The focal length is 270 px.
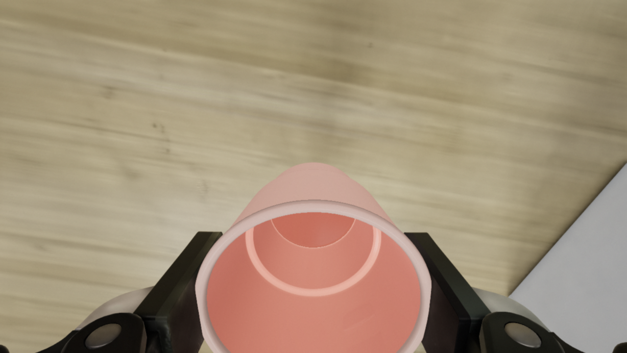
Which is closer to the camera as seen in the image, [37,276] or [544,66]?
[544,66]

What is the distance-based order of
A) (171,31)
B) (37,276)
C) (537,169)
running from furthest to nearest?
(37,276) > (537,169) > (171,31)

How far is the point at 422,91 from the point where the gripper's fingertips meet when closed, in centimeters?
11.5

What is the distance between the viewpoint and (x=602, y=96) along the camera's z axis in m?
0.160

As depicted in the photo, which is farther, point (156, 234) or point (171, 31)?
point (156, 234)

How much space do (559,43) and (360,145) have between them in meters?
0.122

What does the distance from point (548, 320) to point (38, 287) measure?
0.343m

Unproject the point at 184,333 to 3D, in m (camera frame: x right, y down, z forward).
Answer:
(-0.030, 0.036, 0.063)

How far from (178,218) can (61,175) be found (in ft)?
0.250

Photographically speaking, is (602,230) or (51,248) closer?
(602,230)

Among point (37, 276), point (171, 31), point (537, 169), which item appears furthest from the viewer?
point (37, 276)

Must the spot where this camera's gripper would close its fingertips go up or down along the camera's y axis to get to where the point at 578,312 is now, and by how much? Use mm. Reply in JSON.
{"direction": "down", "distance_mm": 52}

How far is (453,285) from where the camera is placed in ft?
0.210

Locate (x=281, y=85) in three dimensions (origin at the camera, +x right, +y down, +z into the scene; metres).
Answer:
(-0.018, -0.053, 0.158)

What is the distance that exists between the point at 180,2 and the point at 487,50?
170 millimetres

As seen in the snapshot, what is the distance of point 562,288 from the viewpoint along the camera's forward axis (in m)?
0.169

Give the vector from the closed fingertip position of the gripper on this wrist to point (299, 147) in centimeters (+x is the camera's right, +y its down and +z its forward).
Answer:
(-0.9, -4.4, 7.0)

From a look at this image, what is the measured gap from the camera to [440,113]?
0.163m

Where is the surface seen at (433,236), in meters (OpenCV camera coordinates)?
(0.081, 0.040, 0.186)

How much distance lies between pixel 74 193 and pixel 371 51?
0.671ft

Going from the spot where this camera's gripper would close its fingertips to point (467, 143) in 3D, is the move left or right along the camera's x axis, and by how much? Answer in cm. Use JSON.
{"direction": "right", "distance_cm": 9.4}

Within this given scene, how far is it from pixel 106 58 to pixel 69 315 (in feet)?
0.619

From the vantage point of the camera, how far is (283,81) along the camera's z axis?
158 mm

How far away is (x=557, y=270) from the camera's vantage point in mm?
176

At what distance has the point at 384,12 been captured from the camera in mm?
148

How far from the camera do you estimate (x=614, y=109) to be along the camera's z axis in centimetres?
16.2

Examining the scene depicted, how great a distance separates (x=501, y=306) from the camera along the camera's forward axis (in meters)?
0.062
